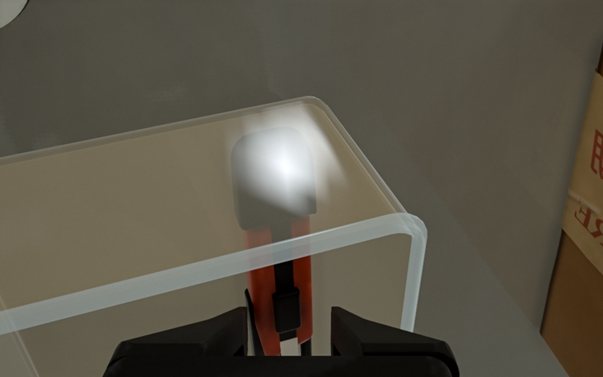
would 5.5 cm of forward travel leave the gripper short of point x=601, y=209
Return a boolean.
false
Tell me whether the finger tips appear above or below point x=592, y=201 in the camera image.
below
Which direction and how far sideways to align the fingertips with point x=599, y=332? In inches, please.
5 right
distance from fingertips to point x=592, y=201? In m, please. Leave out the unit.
0.11
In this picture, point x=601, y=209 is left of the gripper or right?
right
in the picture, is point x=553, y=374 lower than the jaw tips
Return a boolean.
true
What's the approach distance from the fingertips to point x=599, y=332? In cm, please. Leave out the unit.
3
